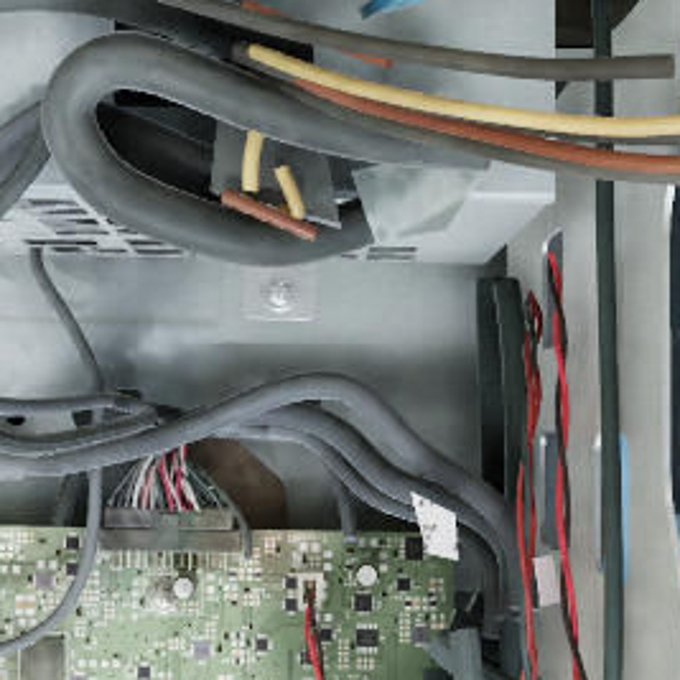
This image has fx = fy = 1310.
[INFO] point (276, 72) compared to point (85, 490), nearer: point (276, 72)
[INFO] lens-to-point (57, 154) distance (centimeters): 20
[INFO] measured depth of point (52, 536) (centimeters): 30
